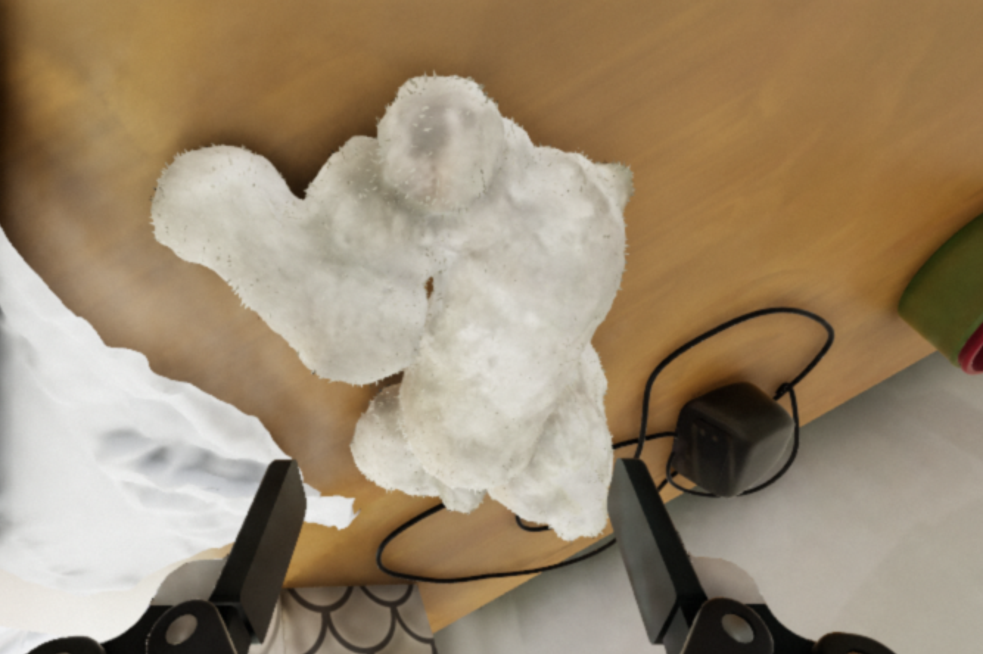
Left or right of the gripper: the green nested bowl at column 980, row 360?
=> Right
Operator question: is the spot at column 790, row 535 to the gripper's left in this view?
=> No
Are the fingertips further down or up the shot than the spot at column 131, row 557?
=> Up
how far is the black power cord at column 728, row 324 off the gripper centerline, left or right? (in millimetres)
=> 153 mm to the right
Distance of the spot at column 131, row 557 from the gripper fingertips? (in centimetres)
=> Approx. 18.4 cm
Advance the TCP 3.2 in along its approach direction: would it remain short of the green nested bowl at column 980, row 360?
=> Yes
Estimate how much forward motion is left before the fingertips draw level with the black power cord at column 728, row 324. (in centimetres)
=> Approx. 12.1 cm
